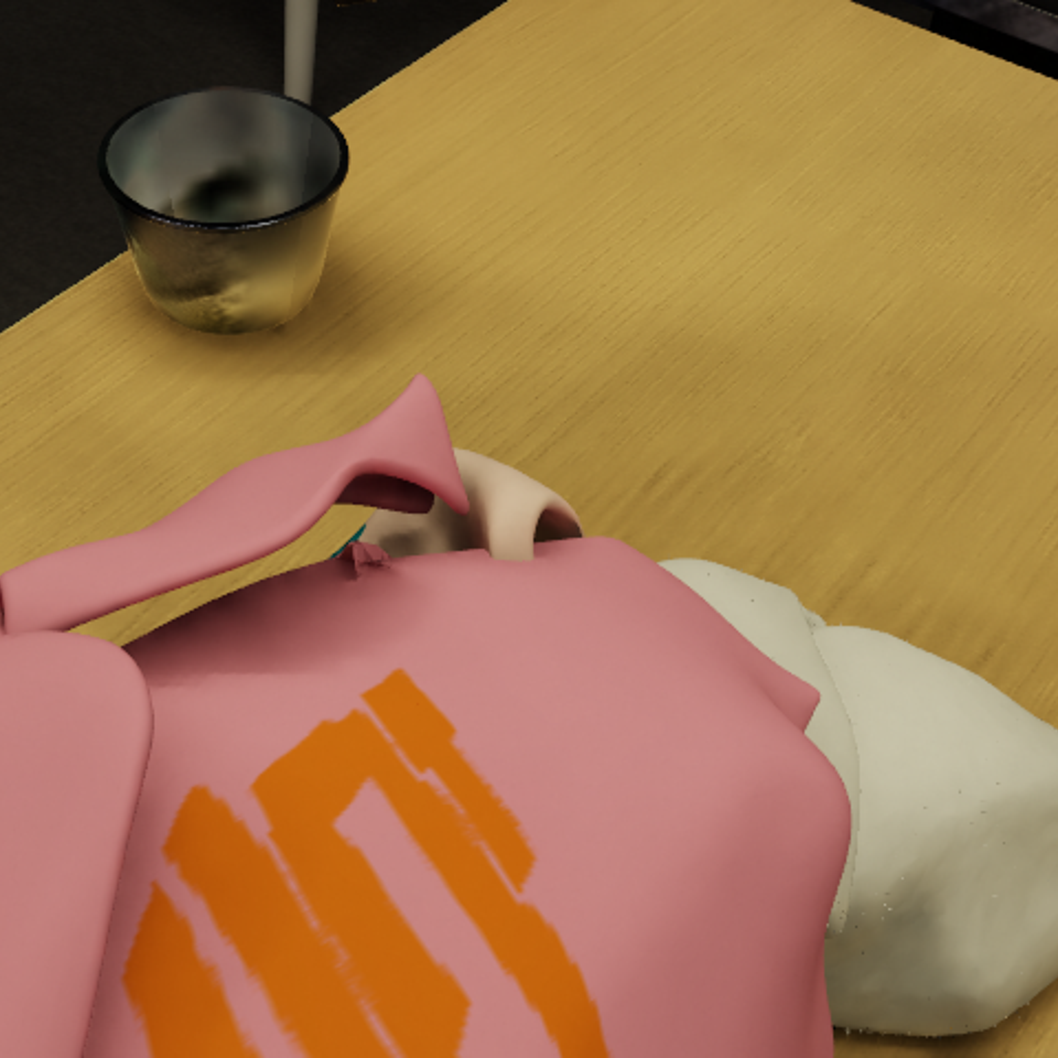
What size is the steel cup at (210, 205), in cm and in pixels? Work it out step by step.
True size ≈ 8.4 cm
Edge pixels: (180, 323), (242, 88)
Size in pixels = sqrt((242 - 180)^2 + (323 - 88)^2) = 243 px
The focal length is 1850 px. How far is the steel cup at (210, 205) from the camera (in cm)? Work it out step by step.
Distance = focal length * true size / size in pixels = 1850 * 8.4 / 243 = 64.0 cm
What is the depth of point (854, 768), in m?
0.412
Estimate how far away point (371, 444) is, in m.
0.353
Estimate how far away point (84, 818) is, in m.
0.278
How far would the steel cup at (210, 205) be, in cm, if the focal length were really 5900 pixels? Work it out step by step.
Distance = focal length * true size / size in pixels = 5900 * 8.4 / 243 = 204.0 cm
